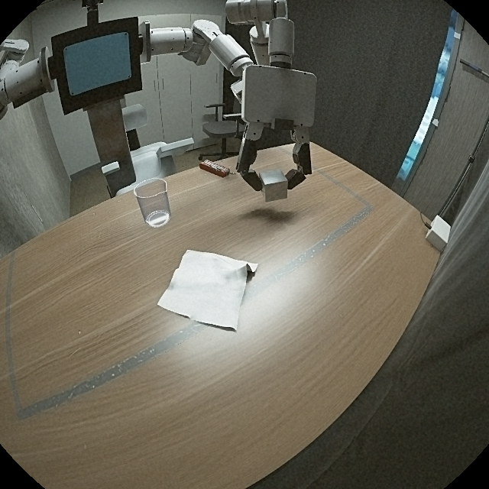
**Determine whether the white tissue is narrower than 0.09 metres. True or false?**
False.

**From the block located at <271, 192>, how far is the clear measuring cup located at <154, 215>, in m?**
0.265

